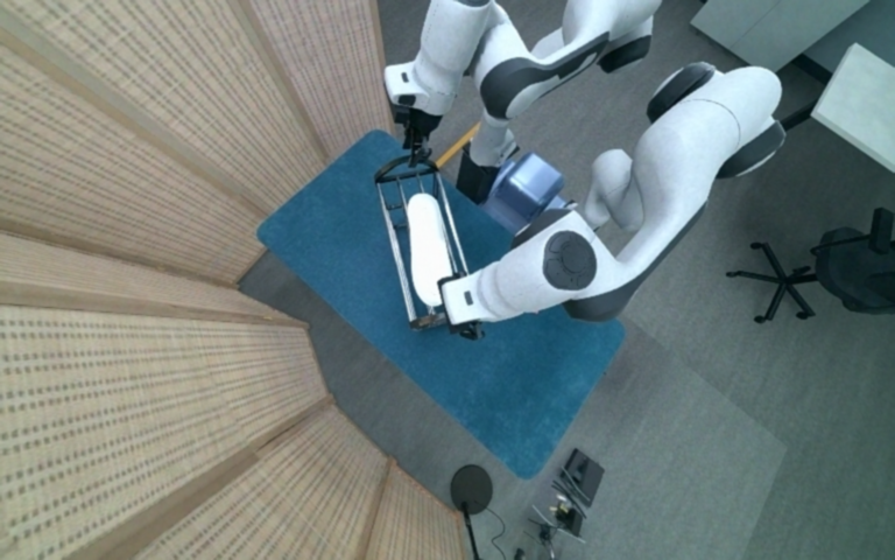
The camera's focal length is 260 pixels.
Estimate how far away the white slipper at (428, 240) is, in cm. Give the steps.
Actual size ≈ 27.6 cm
Edges: (426, 193), (433, 305)
Apparent size = √((433 − 426)² + (305 − 193)²) = 112 px
Depth = focal length × actual size / apparent size = 260 × 27.6 / 112 = 64.1 cm
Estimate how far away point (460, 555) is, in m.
1.179
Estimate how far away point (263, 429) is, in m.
0.931
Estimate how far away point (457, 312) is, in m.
0.381
